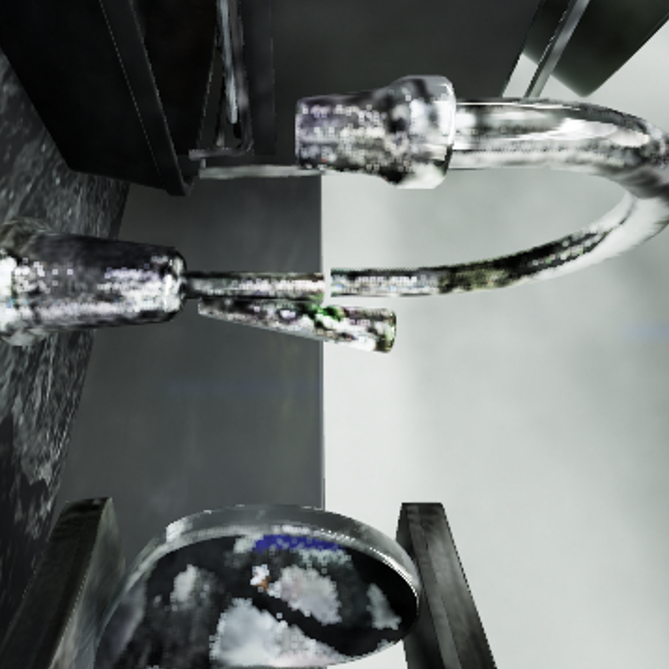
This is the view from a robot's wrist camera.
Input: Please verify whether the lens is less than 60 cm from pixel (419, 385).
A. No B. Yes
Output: B. Yes
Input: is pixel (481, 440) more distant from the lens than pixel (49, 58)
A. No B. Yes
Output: B. Yes
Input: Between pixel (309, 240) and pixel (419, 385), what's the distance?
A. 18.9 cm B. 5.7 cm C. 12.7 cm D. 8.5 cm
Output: D. 8.5 cm
